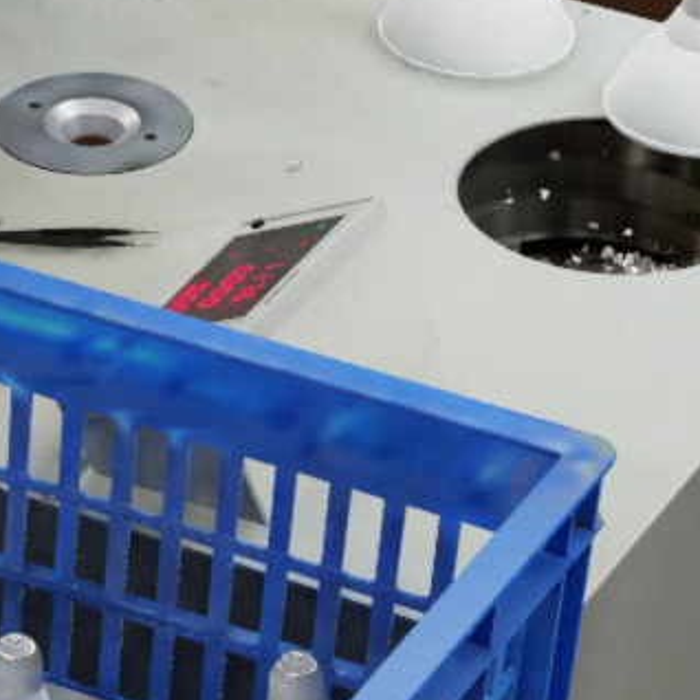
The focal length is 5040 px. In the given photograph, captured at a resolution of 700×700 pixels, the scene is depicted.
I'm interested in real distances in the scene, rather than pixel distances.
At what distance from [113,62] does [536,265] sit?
0.332 metres

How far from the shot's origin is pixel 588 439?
2440 mm

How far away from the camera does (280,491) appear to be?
8.248 feet

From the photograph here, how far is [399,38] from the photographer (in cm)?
303.8

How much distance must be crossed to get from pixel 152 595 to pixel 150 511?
44mm

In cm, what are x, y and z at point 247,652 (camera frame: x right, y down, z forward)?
(-5.2, 15.4, 256.7)

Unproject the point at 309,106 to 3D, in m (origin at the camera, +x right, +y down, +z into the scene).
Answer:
(-0.024, -0.144, 2.989)

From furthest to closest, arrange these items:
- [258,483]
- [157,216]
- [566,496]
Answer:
[157,216] → [258,483] → [566,496]

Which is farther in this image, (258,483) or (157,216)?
(157,216)

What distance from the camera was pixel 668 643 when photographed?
272.1 centimetres

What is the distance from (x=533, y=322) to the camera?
2.792 m

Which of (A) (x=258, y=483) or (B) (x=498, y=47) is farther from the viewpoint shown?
(B) (x=498, y=47)

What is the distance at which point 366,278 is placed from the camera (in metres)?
2.719

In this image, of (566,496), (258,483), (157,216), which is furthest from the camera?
(157,216)

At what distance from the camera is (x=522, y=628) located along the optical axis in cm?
244.6

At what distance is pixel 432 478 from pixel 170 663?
206mm

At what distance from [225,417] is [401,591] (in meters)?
0.123

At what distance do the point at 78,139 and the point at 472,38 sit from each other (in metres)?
0.244

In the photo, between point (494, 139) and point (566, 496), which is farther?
point (494, 139)

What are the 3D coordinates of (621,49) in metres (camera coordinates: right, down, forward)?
(0.165, -0.183, 3.059)

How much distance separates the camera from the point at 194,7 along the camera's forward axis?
3.088m

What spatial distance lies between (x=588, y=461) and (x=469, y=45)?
2.097 feet

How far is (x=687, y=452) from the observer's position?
2.686 meters
